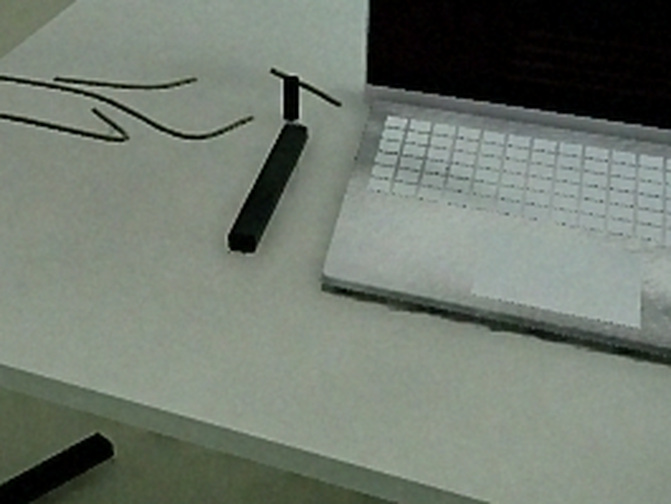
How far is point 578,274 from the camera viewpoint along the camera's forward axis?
1195 millimetres

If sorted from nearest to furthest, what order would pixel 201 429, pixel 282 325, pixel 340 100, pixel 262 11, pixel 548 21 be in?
pixel 201 429 < pixel 282 325 < pixel 548 21 < pixel 340 100 < pixel 262 11

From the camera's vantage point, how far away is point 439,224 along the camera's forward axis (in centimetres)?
126.3

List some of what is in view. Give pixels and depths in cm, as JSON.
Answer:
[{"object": "black bar", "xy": [267, 183], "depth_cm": 131.8}, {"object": "silver laptop", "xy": [644, 181], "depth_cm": 130.7}]

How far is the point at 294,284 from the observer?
1220 millimetres

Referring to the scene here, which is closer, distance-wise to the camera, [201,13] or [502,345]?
[502,345]

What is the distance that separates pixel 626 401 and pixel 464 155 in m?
0.338

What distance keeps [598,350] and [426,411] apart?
14.5 cm

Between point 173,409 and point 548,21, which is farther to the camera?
point 548,21

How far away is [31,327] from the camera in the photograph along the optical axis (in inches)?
46.51

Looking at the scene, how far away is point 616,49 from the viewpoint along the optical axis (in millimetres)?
1348

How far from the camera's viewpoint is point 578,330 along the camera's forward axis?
44.83 inches

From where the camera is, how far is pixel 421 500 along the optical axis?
1030 millimetres

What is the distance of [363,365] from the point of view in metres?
1.129

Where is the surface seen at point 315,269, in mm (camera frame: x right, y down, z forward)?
(-17, 15, 1237)

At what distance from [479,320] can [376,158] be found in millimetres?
240

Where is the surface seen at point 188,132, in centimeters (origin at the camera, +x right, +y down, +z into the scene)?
(-14.1, -11.5, 143.7)

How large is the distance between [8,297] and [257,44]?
0.491 m
